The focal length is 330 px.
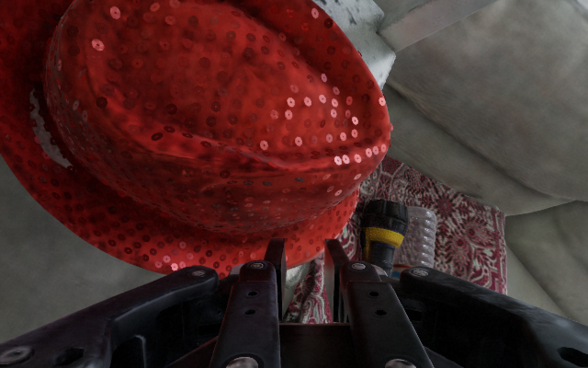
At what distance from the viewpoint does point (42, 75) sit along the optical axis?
18.5 cm

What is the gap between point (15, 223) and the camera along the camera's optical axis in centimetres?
36.2

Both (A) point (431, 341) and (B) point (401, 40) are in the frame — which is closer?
(A) point (431, 341)

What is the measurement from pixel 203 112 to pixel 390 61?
0.832 ft

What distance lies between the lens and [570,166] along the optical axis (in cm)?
51.6

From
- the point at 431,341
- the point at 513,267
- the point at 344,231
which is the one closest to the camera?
the point at 431,341

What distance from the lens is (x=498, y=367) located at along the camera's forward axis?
87 millimetres

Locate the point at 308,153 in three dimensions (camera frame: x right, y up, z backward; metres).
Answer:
(0.008, 0.016, -0.175)

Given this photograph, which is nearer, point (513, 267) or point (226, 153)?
point (226, 153)

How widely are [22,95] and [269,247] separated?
0.16 meters

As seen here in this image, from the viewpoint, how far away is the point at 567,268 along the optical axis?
75.8 centimetres

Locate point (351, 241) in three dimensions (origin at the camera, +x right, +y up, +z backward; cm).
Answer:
(8.2, -8.2, -47.4)

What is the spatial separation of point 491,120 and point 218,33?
1.568 ft

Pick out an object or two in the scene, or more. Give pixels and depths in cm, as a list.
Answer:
- black torch (390, 216): 47.2 cm

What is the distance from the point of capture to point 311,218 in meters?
0.25

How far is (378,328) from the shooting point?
2.55 inches

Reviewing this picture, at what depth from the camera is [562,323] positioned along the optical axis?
0.242ft

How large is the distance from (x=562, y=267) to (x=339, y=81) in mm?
860
